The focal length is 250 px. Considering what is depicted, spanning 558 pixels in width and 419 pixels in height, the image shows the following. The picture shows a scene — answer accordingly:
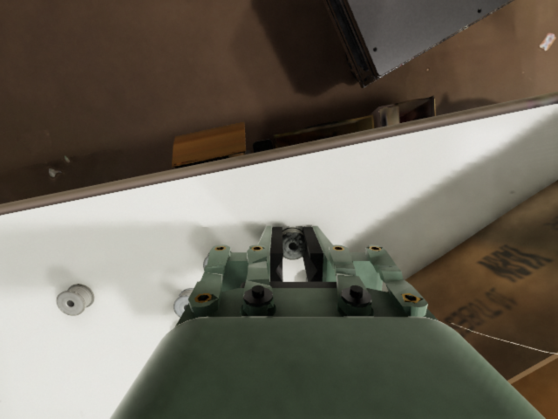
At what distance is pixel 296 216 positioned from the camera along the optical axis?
19.0 centimetres

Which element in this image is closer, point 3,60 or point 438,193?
point 438,193

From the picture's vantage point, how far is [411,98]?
975 millimetres

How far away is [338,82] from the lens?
3.153 feet

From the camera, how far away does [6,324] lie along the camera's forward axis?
21.2cm

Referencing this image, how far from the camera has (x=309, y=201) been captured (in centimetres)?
18.7

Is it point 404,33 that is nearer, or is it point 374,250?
point 374,250

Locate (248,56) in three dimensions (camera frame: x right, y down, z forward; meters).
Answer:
(-0.116, -0.575, 0.940)

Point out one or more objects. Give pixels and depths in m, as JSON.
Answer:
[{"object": "gray bobbin", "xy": [83, 294], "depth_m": 0.197}]

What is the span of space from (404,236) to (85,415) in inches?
13.07

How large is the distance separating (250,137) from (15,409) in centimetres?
92.0

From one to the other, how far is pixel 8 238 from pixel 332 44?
105.6 cm

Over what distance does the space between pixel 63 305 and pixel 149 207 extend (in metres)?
0.10

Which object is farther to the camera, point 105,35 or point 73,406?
point 105,35

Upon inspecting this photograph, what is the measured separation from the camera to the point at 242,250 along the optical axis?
0.645ft

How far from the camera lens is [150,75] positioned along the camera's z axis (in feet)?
3.13

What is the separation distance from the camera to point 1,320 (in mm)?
211

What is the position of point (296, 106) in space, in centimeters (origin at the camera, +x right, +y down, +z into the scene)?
(6.7, -40.2, 98.2)
